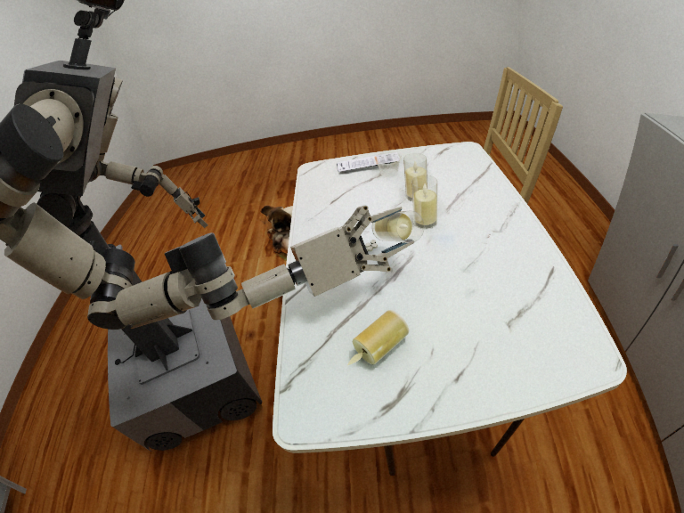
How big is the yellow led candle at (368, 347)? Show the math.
True size: about 10.4 cm
Opposite edges: (349, 365), (402, 317)
Apparent size = sqrt((402 - 349)^2 + (365 - 317)^2) = 72 px
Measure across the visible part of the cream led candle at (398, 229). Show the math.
True size: about 4.9 cm
Opposite edges: (398, 211), (398, 242)
Apparent size = 242 - 211 = 31 px
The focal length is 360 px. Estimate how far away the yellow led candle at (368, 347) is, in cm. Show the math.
Distance = focal length * true size / apparent size = 360 * 10.4 / 72 = 52.0 cm
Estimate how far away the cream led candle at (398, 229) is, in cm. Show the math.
Distance = focal length * true size / apparent size = 360 * 4.9 / 31 = 56.9 cm
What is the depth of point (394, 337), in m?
0.50
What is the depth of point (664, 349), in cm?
81.1
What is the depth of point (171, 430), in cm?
105.3
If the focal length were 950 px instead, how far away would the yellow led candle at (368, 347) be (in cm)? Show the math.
Distance = focal length * true size / apparent size = 950 * 10.4 / 72 = 137.2 cm
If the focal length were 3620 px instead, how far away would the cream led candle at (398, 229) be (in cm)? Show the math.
Distance = focal length * true size / apparent size = 3620 * 4.9 / 31 = 572.2 cm
